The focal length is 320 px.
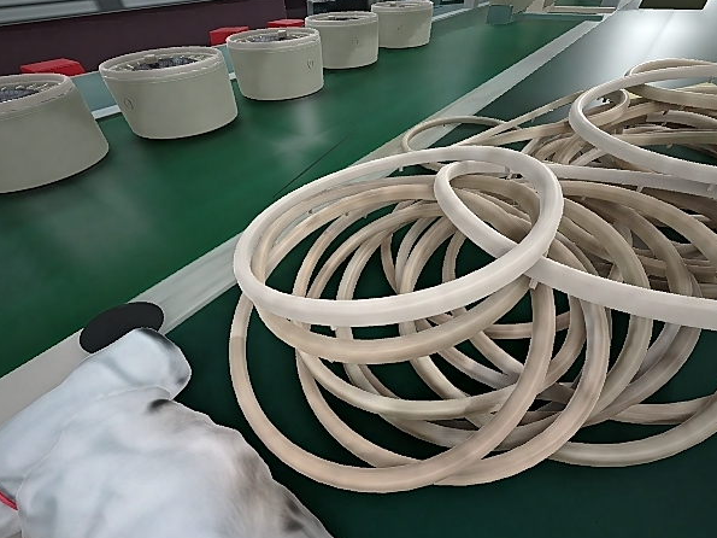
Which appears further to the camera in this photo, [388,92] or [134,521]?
[388,92]

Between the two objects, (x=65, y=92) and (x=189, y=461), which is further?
(x=65, y=92)

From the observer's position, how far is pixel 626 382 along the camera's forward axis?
112mm

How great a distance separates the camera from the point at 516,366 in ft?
0.43

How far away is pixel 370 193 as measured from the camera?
0.17 m

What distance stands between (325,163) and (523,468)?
12.22 inches

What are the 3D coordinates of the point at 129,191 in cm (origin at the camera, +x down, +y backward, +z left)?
(-7.4, -31.3, 22.4)

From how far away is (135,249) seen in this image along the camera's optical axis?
9.63 inches

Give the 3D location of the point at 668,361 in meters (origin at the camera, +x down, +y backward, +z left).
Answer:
(0.037, -0.121, -0.121)

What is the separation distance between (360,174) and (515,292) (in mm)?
130

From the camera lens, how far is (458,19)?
1.06 metres

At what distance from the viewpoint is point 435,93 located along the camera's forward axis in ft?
1.65

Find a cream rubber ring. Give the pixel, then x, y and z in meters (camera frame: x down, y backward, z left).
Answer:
[254,291], at (0.008, -0.108, 0.036)

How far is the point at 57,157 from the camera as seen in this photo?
32.2 centimetres

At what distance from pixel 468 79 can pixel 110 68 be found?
518 mm

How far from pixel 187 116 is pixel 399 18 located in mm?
568

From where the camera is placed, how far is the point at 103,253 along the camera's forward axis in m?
0.24
